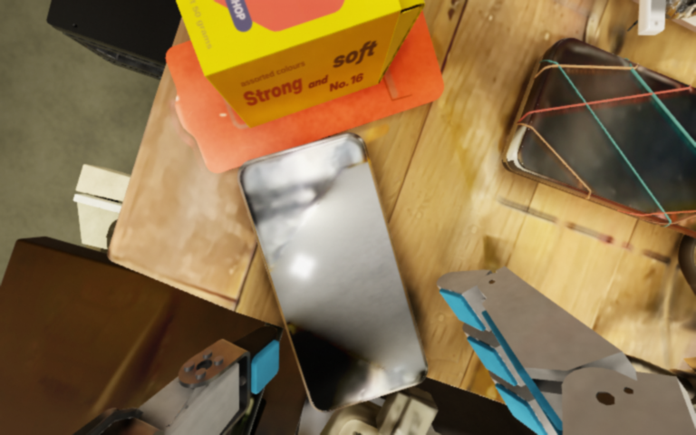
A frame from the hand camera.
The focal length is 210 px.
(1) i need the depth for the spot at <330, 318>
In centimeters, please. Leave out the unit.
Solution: 12.9
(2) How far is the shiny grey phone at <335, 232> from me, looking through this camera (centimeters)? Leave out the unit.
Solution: 12.5
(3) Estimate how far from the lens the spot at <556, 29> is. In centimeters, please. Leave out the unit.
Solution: 13.5
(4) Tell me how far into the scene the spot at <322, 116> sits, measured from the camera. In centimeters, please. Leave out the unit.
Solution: 13.0
